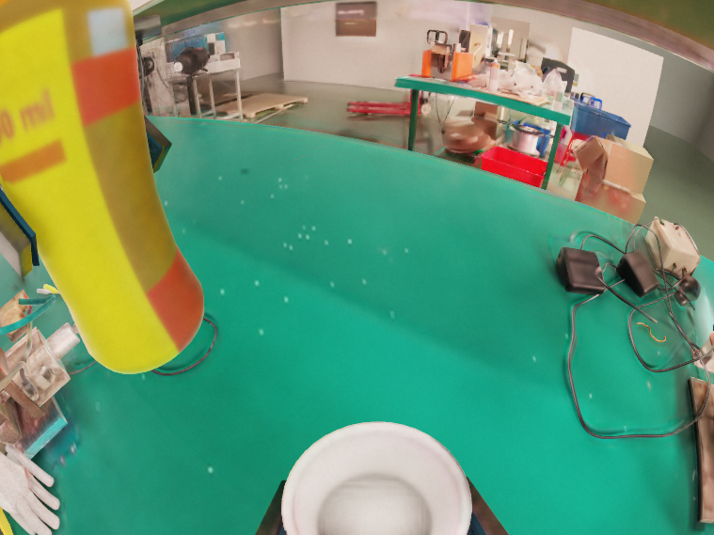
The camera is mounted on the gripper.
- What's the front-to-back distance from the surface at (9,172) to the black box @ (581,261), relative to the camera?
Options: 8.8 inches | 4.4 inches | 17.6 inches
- 17.6 inches
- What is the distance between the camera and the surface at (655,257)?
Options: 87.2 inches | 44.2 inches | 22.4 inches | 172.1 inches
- 22.4 inches
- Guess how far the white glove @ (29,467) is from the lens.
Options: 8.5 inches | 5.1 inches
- 8.5 inches
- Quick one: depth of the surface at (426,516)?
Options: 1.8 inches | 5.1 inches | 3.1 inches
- 5.1 inches
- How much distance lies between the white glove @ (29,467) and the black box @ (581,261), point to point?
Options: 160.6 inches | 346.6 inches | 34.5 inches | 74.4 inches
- 34.5 inches
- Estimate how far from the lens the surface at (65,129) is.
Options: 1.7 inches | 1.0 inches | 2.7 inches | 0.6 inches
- 2.7 inches
